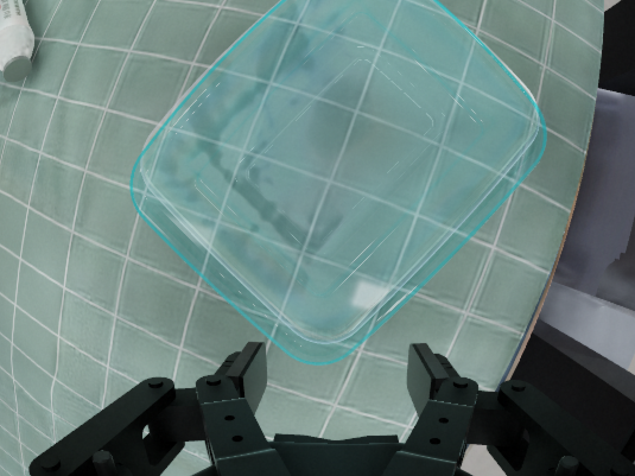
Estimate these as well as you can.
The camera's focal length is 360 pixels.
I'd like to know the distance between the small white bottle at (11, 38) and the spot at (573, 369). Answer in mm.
566 mm
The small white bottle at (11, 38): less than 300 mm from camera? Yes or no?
yes
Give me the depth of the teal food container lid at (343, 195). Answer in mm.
124 mm
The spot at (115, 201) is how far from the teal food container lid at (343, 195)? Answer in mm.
141 mm
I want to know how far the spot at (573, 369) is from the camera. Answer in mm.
289 mm
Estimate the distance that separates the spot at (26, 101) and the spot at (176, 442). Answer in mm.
247 mm
